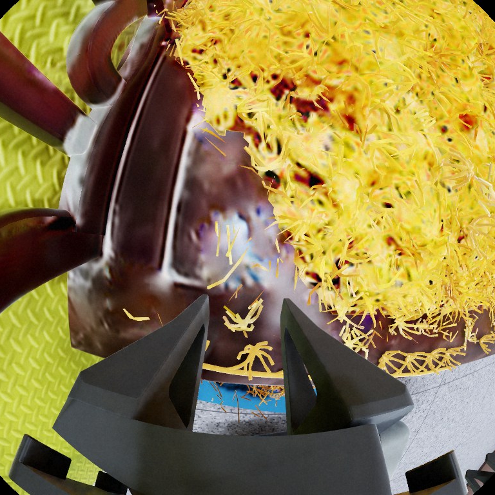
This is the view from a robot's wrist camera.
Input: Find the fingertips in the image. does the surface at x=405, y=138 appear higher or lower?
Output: Higher.
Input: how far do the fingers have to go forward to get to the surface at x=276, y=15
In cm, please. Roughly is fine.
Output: Approx. 6 cm.
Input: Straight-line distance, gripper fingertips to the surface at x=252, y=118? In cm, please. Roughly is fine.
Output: Approx. 11 cm.
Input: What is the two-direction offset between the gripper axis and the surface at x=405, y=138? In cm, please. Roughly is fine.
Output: Right by 9 cm, then up by 9 cm.
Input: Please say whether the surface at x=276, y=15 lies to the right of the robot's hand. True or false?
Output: True.
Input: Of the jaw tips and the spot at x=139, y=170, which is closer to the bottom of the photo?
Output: The jaw tips.
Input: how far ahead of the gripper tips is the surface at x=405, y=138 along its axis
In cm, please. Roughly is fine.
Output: Approx. 3 cm.
